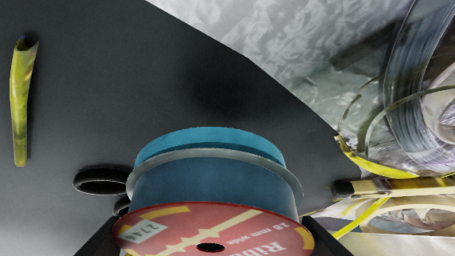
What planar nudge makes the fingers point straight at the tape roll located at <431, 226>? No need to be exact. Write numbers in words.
Right: twenty-four centimetres / down: fourteen centimetres

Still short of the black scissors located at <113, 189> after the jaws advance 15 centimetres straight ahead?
No

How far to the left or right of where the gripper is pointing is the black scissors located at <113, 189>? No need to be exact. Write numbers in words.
Left: eight centimetres

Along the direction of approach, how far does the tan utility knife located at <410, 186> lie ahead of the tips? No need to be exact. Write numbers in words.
Eight centimetres

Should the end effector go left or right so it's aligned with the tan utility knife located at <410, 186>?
Right

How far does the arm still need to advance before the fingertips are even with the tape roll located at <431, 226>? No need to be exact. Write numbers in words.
Eleven centimetres

